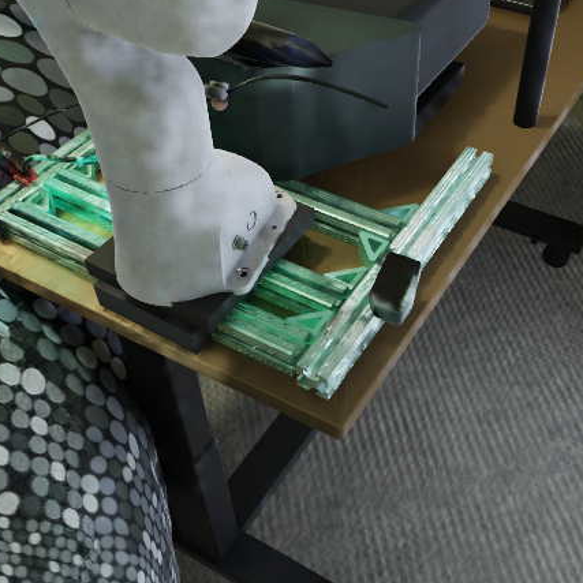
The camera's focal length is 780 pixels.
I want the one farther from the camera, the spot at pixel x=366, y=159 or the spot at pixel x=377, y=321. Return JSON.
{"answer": "spot at pixel x=366, y=159"}
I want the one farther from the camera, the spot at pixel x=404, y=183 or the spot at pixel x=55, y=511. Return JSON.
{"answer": "spot at pixel x=404, y=183"}
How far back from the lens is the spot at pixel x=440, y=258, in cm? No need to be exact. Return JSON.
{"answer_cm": 92}
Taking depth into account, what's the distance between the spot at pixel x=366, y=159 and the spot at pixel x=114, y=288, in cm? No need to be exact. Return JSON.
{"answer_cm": 40}
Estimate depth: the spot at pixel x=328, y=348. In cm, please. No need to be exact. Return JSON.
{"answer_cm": 81}
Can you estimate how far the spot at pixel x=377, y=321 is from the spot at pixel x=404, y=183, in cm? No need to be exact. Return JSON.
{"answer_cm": 26}
